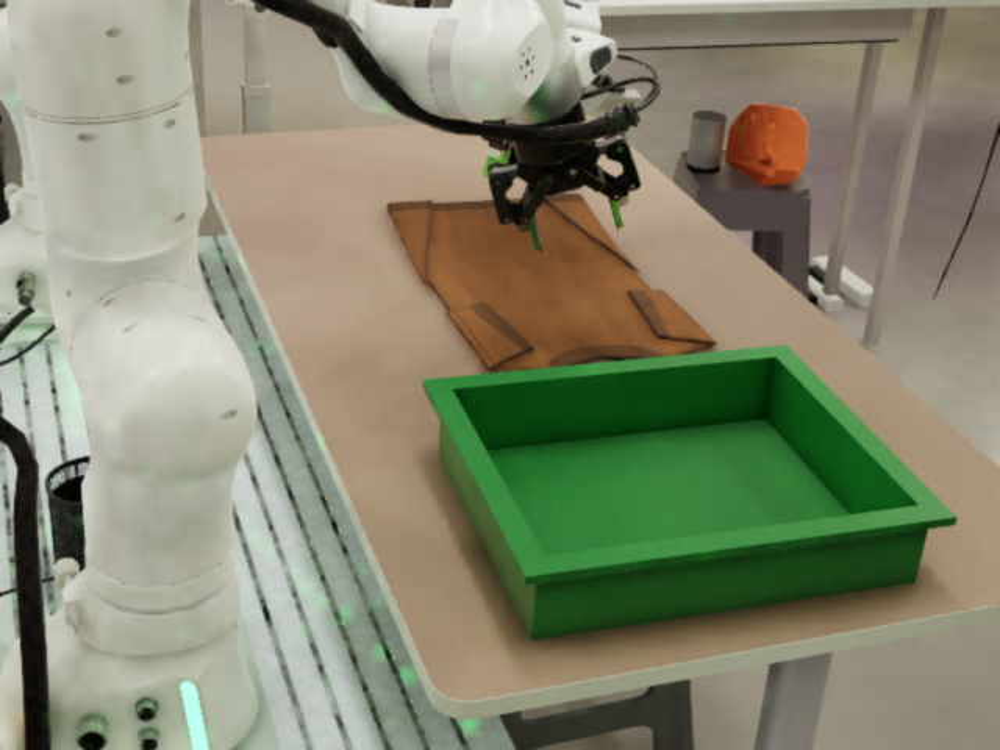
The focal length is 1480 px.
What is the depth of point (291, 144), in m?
2.05
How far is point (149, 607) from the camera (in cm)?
109.9
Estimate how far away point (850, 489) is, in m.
1.30
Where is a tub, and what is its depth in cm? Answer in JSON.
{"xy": [625, 536], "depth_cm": 125.4}
